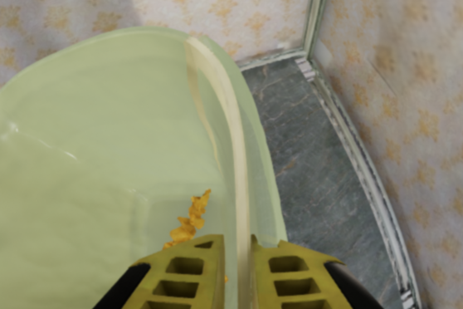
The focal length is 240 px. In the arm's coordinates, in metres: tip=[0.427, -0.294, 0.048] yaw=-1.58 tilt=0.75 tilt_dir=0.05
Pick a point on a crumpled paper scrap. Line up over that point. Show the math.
Crumpled paper scrap: pixel (185, 228)
Going straight down, the gripper lands at: (242, 237)
Error right in the picture ≈ -0.098 m
Error up in the picture ≈ 0.008 m
Picture right, in the arm's axes = (cos(yaw), sin(yaw)) = (cos(-1.58), sin(-1.58)) = (-0.009, -1.000)
Picture up, in the arm's axes = (-sin(yaw), cos(yaw)) = (1.000, -0.009)
Move = error right · picture right + error up · picture up = -0.098 · (-0.009, -1.000) + 0.008 · (1.000, -0.009) = (0.009, 0.098) m
Goal = tip + move = (0.427, -0.294) + (0.009, 0.098) = (0.436, -0.196) m
Length of the move = √(0.009² + 0.098²) = 0.098 m
Lined up to begin with (within 0.02 m)? 0.098 ≥ 0.02, so no
